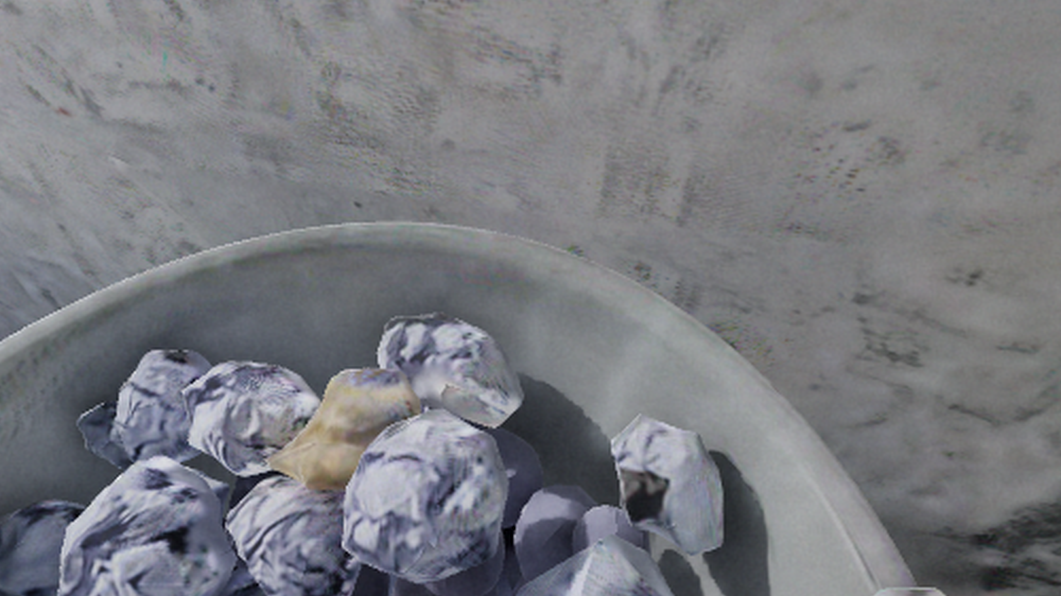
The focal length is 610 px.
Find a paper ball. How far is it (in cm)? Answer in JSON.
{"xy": [395, 522], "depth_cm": 14.2}
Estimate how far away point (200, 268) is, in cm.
23.6
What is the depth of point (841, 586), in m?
0.16
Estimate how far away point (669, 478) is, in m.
0.18
